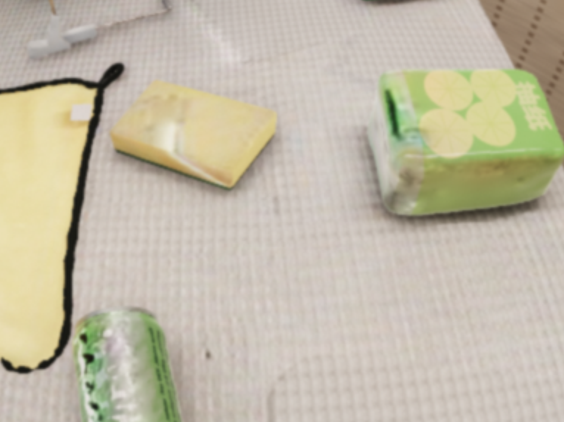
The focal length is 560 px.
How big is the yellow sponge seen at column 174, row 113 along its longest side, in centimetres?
11.4 cm
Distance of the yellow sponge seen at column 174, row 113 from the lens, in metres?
0.441 m
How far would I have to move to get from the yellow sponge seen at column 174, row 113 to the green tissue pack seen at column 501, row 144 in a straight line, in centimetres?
24.9 cm
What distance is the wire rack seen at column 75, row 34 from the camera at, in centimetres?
54.4 cm
